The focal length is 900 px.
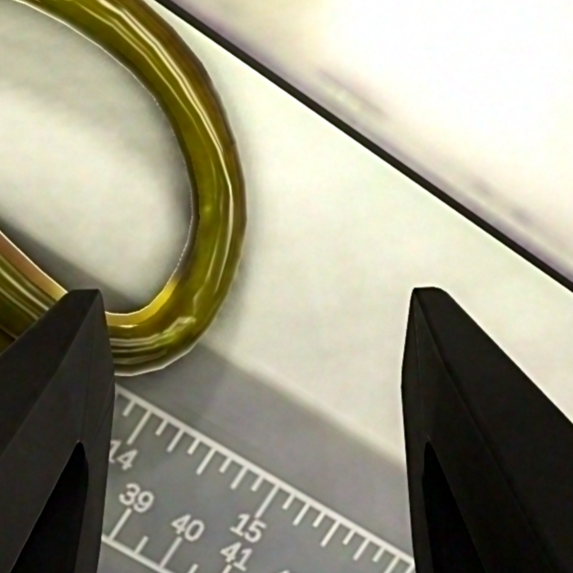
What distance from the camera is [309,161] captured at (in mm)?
146

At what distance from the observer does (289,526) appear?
0.158m

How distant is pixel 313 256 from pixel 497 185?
0.033 m

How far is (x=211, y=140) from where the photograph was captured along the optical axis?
0.134 metres

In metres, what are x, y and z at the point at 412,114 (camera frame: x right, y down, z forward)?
(0.021, -0.028, 0.146)

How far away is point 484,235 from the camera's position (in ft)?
0.498

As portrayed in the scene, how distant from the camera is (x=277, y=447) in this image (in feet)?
0.509

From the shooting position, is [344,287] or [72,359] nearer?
[72,359]

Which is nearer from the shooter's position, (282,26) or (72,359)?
(72,359)

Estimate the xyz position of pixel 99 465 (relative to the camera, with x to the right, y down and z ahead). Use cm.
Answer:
(-1.8, 1.7, 8.8)

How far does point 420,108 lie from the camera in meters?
0.145

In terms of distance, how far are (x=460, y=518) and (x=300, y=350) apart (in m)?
0.072

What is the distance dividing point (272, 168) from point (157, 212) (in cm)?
2.0

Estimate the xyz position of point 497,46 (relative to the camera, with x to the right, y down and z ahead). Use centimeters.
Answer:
(3.4, -3.9, 14.5)

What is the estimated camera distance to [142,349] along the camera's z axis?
0.139 m

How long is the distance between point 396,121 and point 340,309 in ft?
0.107

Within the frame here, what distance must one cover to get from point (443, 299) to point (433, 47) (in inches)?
2.84

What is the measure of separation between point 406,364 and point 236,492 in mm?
71

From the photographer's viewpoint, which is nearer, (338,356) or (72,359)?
(72,359)

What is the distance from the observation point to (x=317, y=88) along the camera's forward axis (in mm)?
143

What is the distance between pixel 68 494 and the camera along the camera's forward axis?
0.082 m
